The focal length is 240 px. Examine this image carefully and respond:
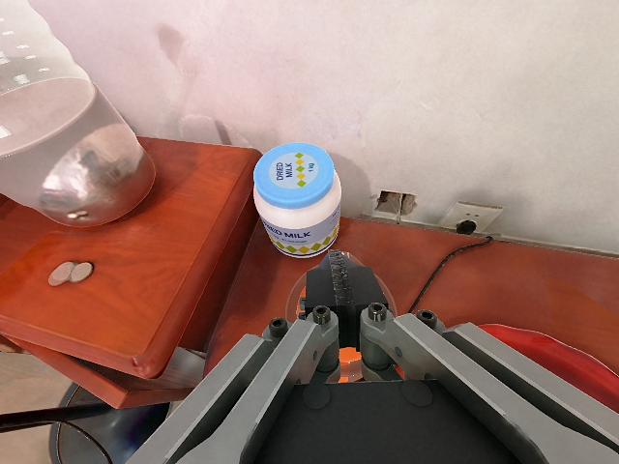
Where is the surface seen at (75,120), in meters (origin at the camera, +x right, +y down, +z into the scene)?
(-0.238, -0.114, 0.243)

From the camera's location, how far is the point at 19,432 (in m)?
0.92

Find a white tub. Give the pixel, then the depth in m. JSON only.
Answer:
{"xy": [282, 224], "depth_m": 0.345}

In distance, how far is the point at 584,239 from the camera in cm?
47.7

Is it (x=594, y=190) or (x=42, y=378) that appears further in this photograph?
(x=42, y=378)

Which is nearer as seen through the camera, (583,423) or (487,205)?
(583,423)

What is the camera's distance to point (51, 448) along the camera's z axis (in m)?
0.89

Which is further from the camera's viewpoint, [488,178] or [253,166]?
[488,178]

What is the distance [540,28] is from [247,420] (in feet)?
1.36

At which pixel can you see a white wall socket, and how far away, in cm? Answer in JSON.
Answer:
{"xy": [471, 217], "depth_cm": 49.6}

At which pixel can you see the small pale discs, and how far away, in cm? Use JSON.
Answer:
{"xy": [61, 277], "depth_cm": 29.5}

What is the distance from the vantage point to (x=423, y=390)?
49 mm

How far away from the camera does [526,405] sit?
0.126ft

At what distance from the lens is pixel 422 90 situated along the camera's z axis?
32.9 cm

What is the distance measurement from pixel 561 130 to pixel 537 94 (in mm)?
72

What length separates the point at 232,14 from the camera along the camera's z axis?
12.19 inches

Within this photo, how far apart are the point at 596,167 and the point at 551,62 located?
7.86 inches

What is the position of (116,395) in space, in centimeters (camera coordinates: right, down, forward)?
(-21.4, 18.2, 26.5)

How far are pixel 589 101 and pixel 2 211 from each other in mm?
834

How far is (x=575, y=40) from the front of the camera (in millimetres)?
253
